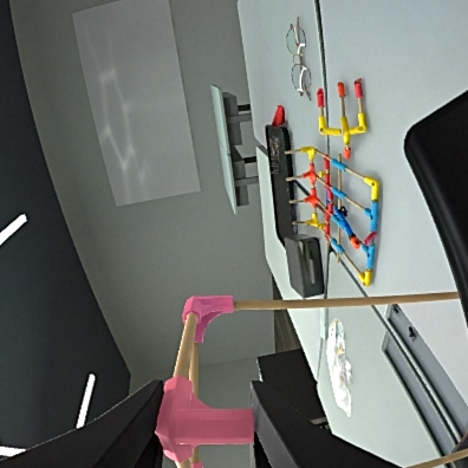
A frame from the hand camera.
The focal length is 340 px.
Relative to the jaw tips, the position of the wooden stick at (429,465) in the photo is lower.
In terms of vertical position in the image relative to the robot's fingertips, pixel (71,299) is further up.
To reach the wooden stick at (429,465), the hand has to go right.
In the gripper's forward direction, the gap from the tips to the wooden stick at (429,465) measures 0.027m.
